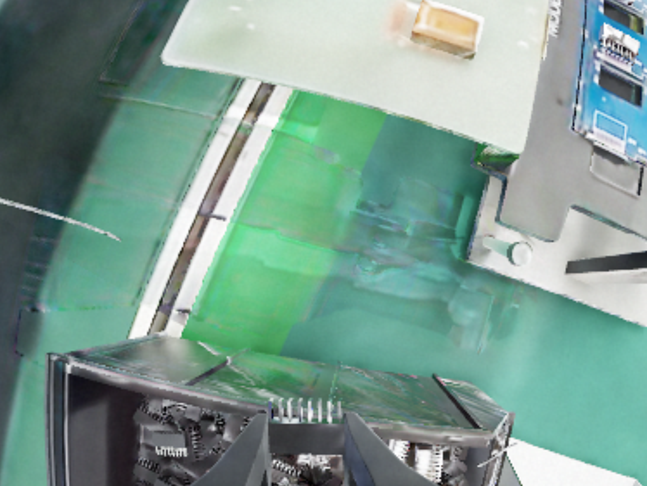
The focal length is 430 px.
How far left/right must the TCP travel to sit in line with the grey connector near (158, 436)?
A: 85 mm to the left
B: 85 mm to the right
A: 85 mm to the left

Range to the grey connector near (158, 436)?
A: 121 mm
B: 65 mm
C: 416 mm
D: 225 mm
D: 225 mm

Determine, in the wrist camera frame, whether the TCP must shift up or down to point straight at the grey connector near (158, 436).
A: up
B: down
B: down

